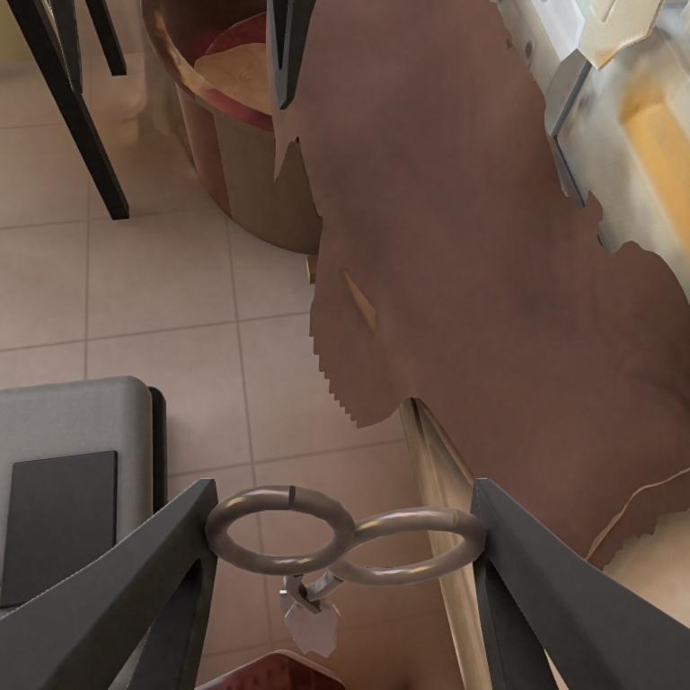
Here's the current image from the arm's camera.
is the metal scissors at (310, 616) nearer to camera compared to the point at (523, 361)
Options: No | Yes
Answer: Yes
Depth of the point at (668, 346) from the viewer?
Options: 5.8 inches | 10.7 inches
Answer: 10.7 inches
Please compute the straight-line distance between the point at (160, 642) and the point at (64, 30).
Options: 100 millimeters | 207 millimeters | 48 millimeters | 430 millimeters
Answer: 207 millimeters
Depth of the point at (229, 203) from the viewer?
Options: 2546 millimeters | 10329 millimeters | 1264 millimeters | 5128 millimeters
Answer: 1264 millimeters
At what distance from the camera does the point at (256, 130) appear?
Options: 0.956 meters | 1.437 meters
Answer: 0.956 meters
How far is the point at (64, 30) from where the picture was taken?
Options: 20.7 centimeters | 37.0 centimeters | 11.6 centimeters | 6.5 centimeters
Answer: 20.7 centimeters
